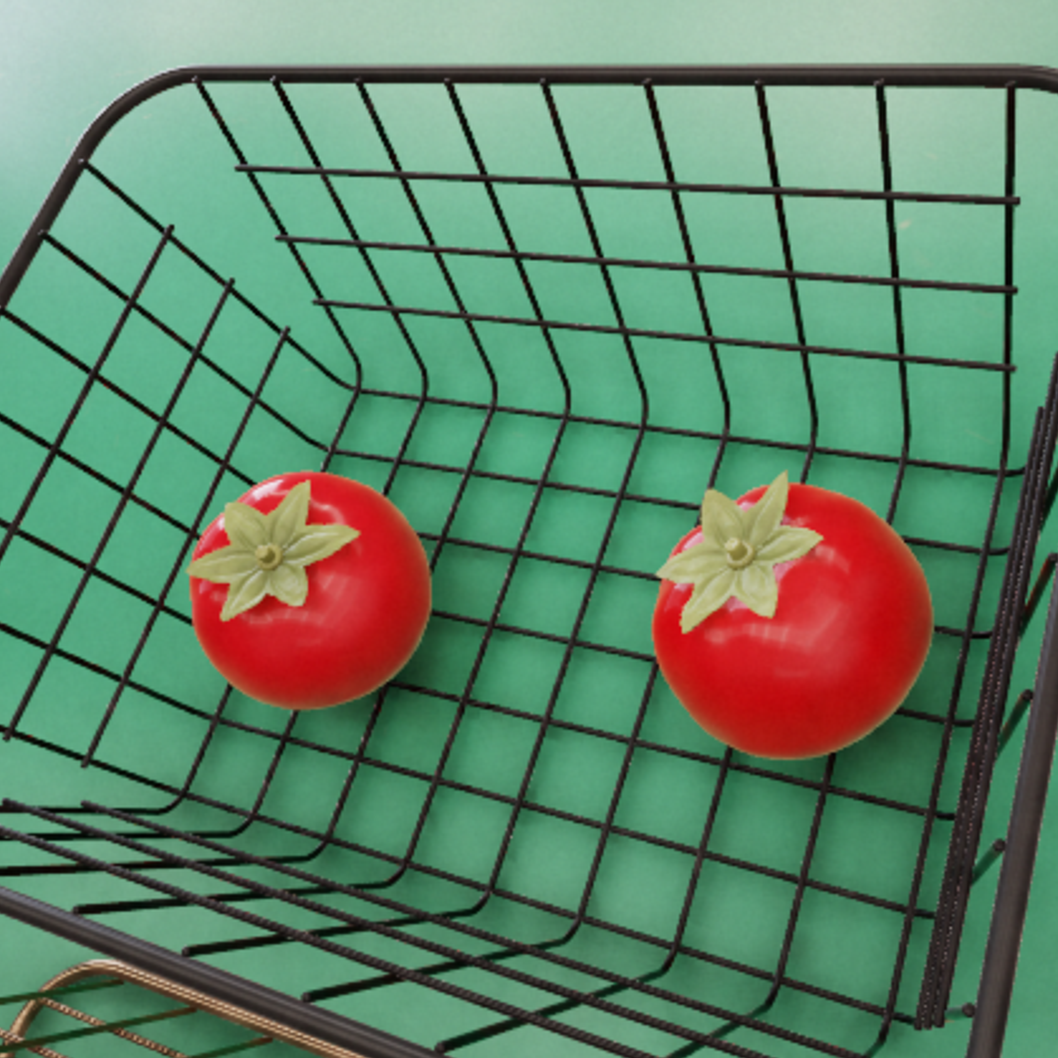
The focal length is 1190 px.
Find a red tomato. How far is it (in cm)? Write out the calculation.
Position in the image: (824, 630)
Edges: (717, 739), (862, 502)
Size in the image = sqrt((862 - 717)^2 + (739 - 502)^2) = 278 px
Actual size: about 6.9 cm
Depth = focal length * actual size / size in the image = 1190 * 6.9 / 278 = 29.5 cm
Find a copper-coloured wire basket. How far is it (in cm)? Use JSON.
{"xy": [160, 986], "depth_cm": 35.0}
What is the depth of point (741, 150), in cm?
42.8
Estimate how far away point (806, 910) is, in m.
0.310
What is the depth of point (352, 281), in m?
0.459
